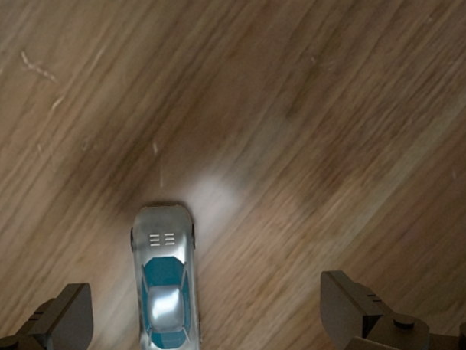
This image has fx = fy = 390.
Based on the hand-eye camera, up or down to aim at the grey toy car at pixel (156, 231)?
up
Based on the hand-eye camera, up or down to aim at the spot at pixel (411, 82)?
up
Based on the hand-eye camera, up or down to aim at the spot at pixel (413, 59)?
up
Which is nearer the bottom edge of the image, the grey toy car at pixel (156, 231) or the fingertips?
the fingertips
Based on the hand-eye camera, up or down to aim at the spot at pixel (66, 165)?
up
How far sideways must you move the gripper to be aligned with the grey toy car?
left 2.5 cm
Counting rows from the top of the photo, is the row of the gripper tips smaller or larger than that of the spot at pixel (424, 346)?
smaller
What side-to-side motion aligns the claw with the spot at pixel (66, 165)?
left 7.1 cm
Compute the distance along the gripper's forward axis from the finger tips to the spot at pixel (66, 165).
6.1 cm
